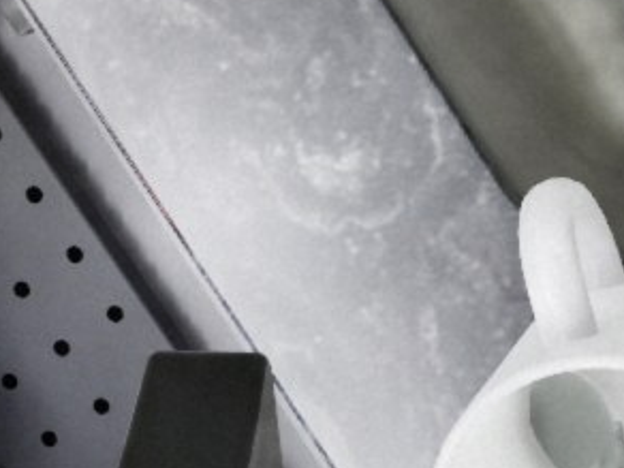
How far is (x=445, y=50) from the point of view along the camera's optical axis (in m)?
0.457

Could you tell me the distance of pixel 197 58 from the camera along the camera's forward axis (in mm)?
453

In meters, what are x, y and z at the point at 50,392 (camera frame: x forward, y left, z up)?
(0.614, 0.094, -0.057)

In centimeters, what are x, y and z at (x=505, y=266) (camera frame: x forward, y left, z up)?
(44.1, -5.1, -0.9)

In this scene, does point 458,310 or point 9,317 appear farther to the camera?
point 9,317

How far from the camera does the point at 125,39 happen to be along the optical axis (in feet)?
1.502

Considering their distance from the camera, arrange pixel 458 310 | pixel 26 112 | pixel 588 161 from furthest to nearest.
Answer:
pixel 26 112 > pixel 588 161 > pixel 458 310

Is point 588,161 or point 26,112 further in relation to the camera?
point 26,112

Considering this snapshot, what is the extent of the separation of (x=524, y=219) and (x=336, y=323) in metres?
0.104

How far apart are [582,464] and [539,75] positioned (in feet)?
0.499

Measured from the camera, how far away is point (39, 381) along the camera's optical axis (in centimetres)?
61.4

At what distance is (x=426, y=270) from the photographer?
44.8 centimetres

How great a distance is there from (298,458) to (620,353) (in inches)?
10.89

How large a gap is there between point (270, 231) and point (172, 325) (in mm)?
152

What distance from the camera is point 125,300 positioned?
1.959ft

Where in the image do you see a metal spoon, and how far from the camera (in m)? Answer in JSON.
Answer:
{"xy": [580, 447], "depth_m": 0.422}

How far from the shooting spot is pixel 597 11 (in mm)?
557

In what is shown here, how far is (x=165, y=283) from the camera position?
607mm
